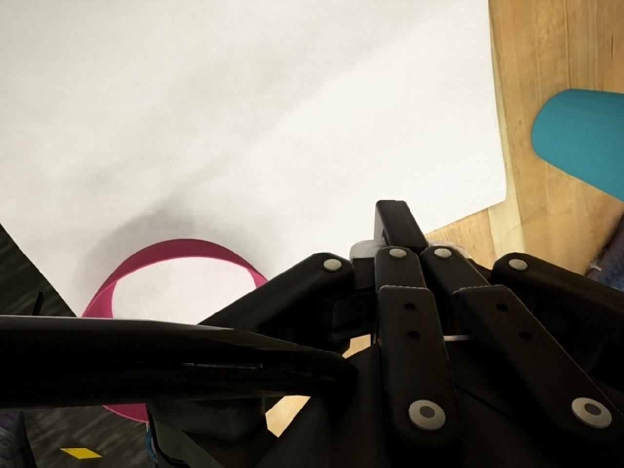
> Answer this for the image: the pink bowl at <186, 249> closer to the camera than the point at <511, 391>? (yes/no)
no
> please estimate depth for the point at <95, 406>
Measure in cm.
157.6 cm
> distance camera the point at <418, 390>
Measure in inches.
3.0 in
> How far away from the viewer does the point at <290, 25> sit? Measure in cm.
25.0 cm
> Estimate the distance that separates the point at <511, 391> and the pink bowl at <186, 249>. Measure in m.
0.199 m
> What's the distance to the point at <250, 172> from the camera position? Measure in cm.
27.5 cm
